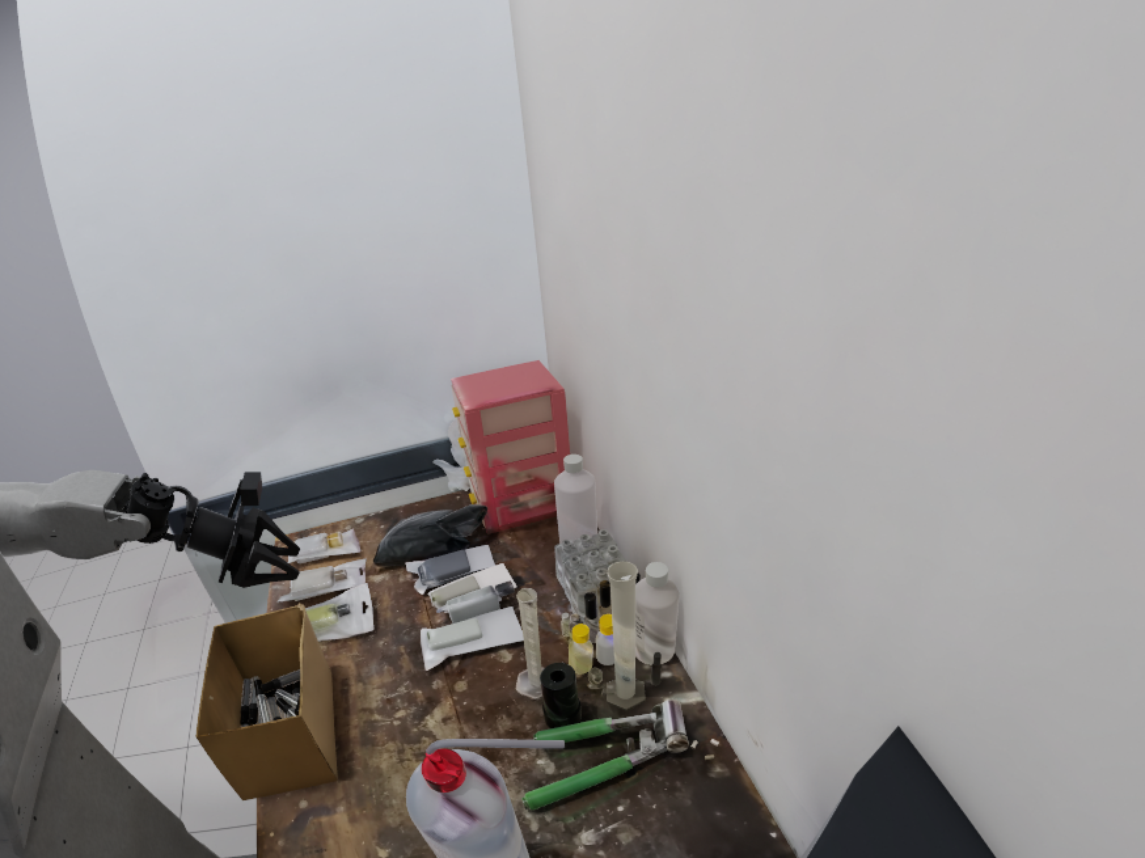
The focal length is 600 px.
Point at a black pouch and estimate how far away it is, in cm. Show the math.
Position in the image: (440, 529)
Edge pixels: (377, 548), (481, 521)
Size in the image = sqrt((481 - 377)^2 + (548 - 521)^2) = 107 px
Actual size ≈ 17.4 cm
Distance = focal length * actual size / size in the image = 600 * 17.4 / 107 = 97.6 cm
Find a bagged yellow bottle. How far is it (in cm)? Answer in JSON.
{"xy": [336, 624], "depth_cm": 81.0}
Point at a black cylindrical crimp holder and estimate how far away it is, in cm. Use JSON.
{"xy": [557, 690], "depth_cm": 61.0}
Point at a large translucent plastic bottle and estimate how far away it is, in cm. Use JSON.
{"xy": [494, 848], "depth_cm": 41.3}
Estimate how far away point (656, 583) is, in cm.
65.4
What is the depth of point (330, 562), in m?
0.95
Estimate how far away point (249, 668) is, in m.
0.71
